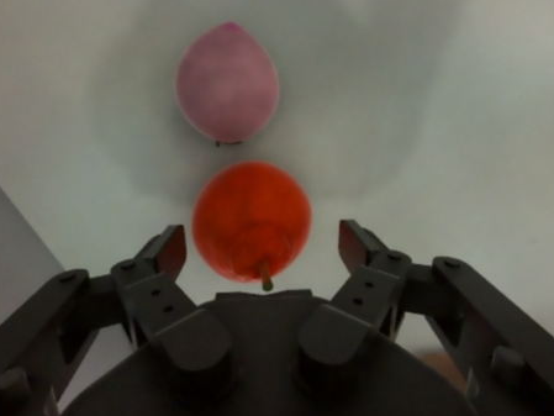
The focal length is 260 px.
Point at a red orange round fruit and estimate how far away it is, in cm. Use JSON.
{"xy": [241, 205], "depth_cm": 15.0}
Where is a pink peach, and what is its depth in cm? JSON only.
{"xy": [216, 96], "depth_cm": 13.9}
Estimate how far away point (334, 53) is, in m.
0.191
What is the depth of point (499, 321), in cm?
6.8
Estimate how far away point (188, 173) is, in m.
0.208
